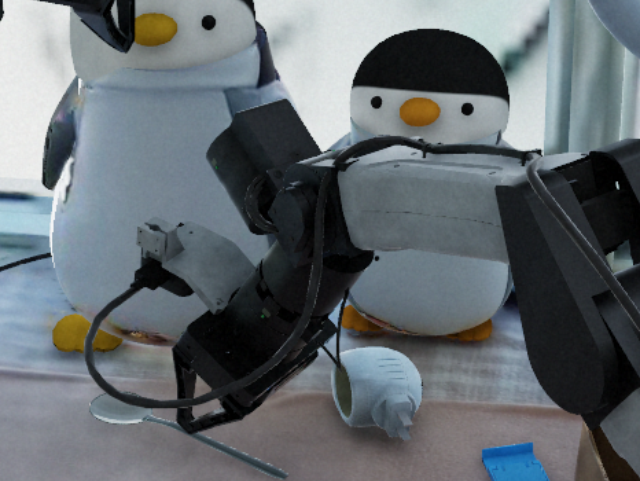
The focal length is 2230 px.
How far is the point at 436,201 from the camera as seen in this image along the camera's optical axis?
4.095 ft

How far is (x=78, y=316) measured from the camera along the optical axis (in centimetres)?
169.9

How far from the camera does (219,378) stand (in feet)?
4.742

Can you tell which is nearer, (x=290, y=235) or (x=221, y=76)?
(x=290, y=235)

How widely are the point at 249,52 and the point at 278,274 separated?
0.847ft

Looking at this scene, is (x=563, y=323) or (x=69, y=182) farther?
(x=69, y=182)

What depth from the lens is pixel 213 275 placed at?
147.3cm

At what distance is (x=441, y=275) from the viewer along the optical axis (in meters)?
1.636

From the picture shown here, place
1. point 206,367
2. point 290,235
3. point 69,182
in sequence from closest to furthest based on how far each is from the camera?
point 290,235 → point 206,367 → point 69,182

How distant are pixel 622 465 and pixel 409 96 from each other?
31.1 centimetres

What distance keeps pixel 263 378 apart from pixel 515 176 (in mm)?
334

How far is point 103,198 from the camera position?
1.620m

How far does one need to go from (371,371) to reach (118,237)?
0.702 feet

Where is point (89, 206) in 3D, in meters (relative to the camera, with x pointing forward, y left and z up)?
(1.628, 0.168, 0.025)

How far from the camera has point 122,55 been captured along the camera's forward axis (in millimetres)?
1594

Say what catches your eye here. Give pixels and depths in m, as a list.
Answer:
- grey plastic spoon (124, 412): 1.599 m

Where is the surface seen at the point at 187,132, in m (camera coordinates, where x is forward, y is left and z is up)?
(1.597, 0.095, 0.077)

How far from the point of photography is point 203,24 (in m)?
1.586
